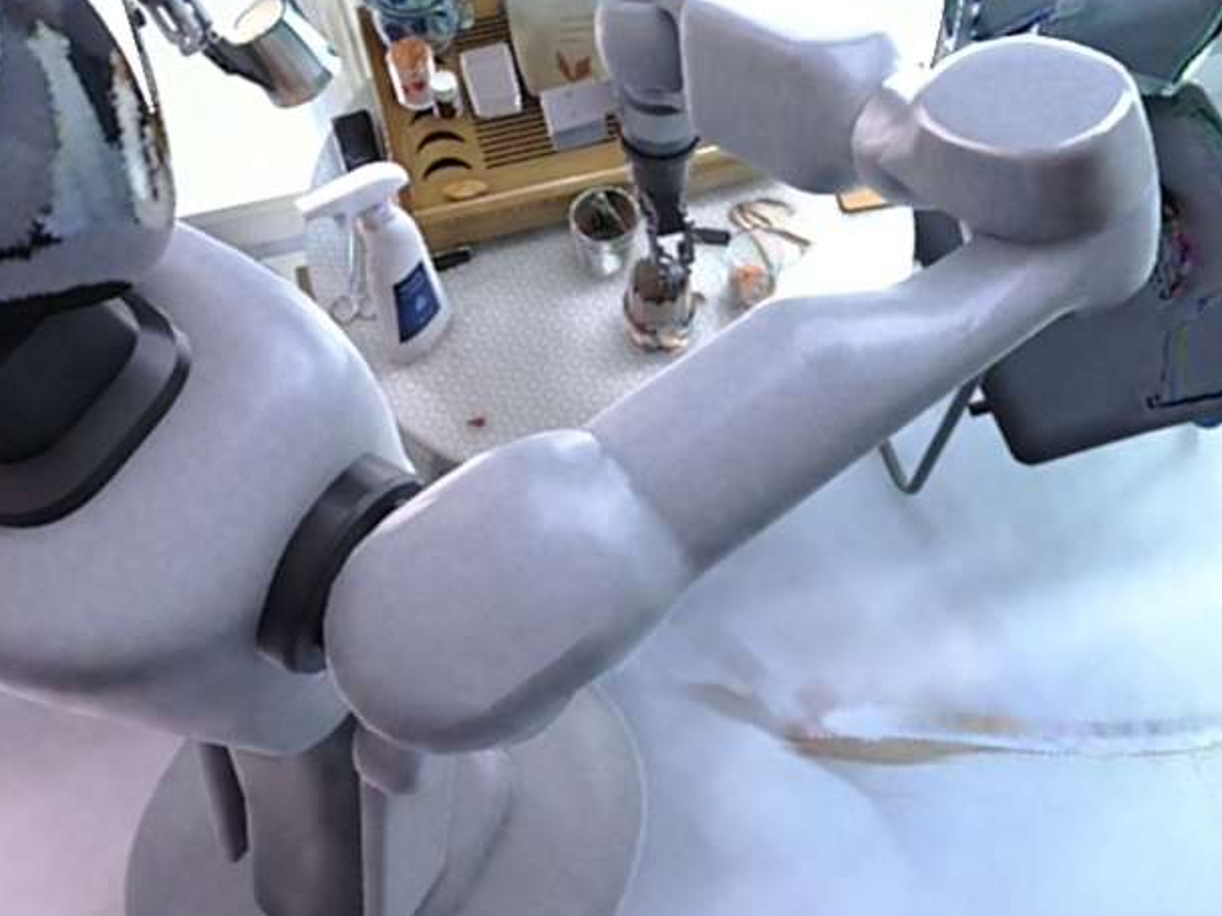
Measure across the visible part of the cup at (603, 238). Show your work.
True span: about 9.3 cm
Opposite edges: (603, 187), (603, 275)
Apparent span = 275 - 187 = 88 px
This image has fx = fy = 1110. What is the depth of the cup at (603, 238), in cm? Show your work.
Distance from the camera = focal length * true span / apparent span = 1110 * 9.3 / 88 = 117.3 cm
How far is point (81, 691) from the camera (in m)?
0.44
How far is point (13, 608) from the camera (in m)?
0.42
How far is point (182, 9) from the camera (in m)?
0.82
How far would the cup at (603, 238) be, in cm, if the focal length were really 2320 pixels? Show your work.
Distance from the camera = focal length * true span / apparent span = 2320 * 9.3 / 88 = 245.2 cm
